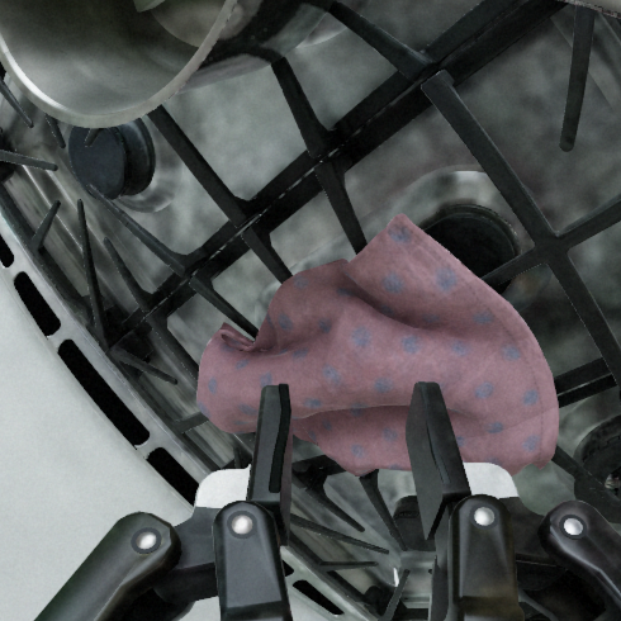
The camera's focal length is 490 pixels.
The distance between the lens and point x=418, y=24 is 27 centimetres.
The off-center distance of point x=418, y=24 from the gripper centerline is 6 centimetres right.
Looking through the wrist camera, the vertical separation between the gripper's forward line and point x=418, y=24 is 10 centimetres up.
